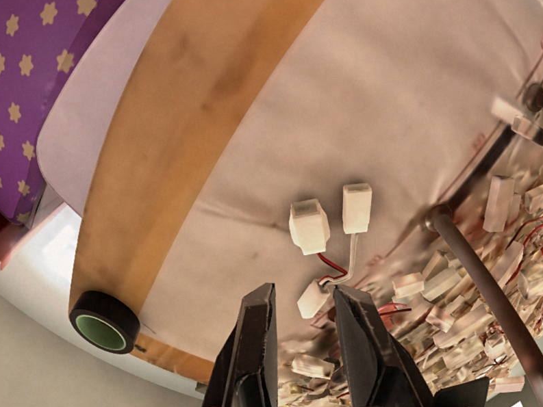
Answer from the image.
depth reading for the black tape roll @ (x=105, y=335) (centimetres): 18.3
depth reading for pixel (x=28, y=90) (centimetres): 42.1
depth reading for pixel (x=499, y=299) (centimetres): 8.1
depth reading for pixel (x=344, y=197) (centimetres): 12.6
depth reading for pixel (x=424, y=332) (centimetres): 15.5
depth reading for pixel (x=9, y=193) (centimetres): 53.6
